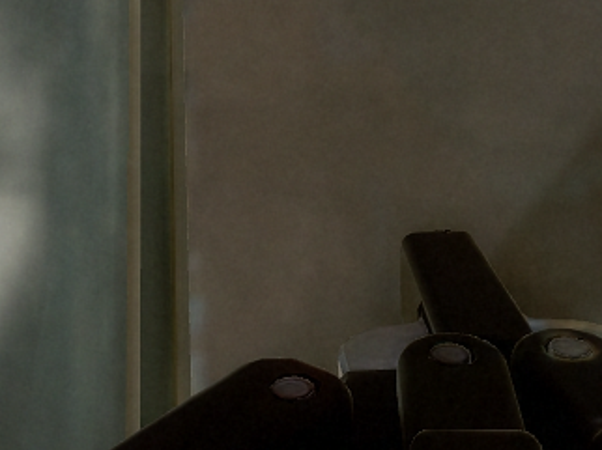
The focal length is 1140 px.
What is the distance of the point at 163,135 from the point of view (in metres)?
0.220

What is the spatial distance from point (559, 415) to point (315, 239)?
8.1cm

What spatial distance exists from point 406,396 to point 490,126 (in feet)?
0.281

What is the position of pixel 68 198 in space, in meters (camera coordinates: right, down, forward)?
(-0.043, -0.005, 0.210)

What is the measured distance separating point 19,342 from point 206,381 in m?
0.037

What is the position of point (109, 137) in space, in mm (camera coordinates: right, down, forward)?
(-36, -17, 214)

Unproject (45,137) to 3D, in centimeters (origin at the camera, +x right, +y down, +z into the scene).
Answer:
(-4.9, -1.7, 21.7)

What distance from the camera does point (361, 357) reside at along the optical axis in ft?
0.452

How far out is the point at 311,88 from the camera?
0.676 feet

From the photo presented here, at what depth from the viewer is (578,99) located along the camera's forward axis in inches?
7.61

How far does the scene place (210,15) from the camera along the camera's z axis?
0.720 feet

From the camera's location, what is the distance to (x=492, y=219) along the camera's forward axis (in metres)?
0.186

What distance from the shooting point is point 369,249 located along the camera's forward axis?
0.618ft

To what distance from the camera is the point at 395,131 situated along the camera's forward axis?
19.8 cm

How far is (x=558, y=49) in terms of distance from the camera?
0.199 m
